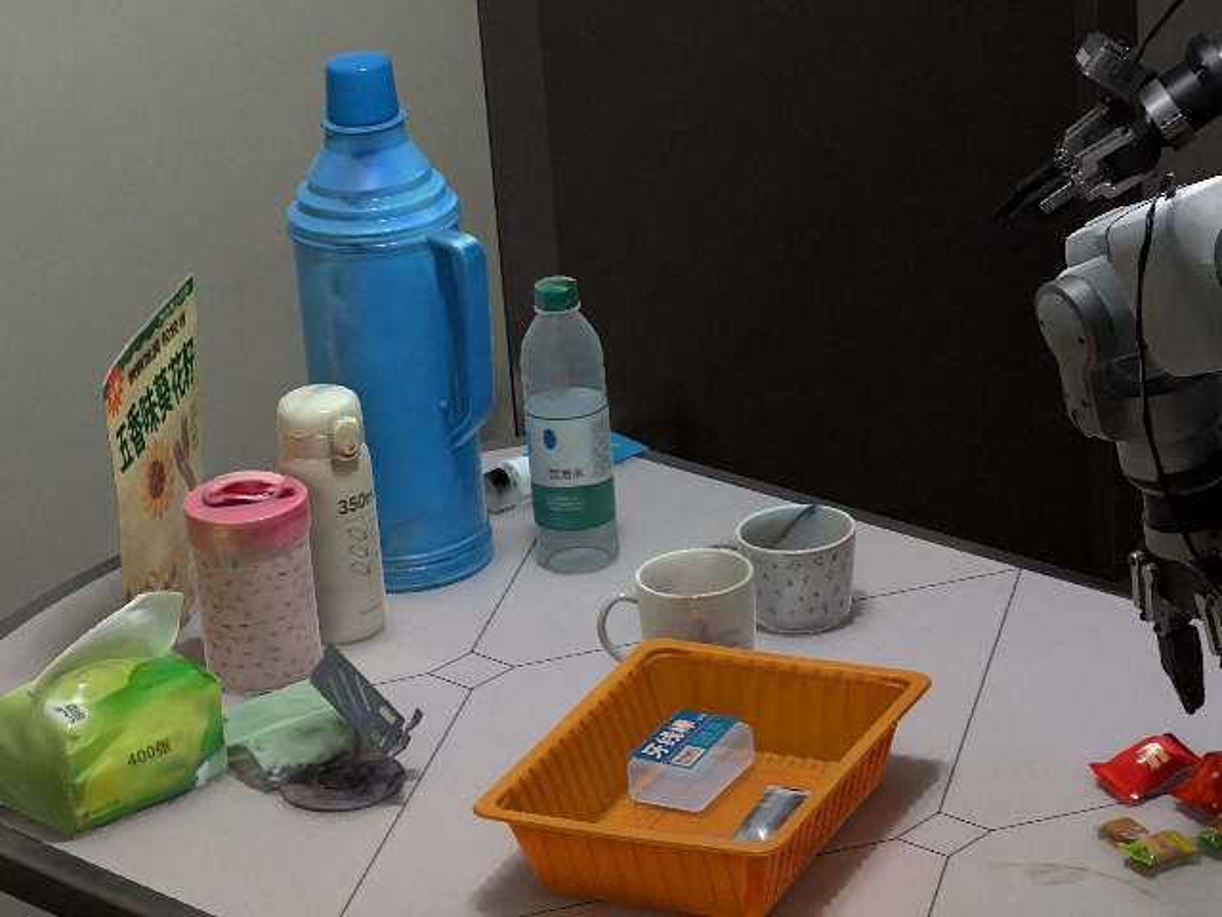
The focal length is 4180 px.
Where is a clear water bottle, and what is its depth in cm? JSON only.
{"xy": [573, 512], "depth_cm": 298.5}
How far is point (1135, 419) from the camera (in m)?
2.444
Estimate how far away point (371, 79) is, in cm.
289.8
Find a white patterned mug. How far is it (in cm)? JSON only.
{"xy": [789, 556], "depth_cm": 285.2}
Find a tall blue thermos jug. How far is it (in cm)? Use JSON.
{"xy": [400, 277], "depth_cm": 291.6}
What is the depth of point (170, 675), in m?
2.721
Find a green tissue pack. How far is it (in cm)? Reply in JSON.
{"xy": [155, 703], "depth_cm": 270.2}
